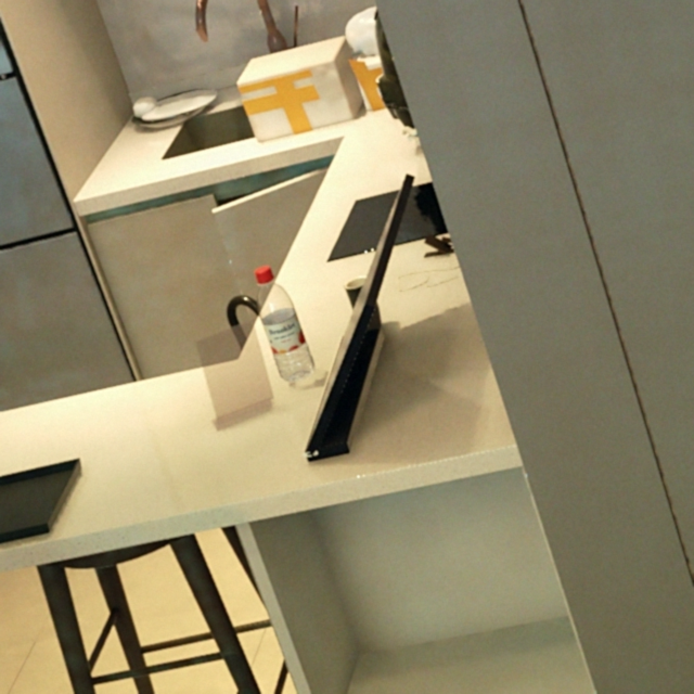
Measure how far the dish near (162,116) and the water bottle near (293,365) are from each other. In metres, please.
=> 1.84 metres.
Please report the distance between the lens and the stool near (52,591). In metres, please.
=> 4.80 metres.
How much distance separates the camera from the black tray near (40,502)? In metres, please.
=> 4.49 metres.
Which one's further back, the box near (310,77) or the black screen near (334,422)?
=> The box.
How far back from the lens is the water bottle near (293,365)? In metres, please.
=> 4.61 metres.
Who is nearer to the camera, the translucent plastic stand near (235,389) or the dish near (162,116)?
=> The translucent plastic stand.
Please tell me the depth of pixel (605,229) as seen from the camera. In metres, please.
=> 3.92 metres.
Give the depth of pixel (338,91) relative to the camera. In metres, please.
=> 5.89 metres.
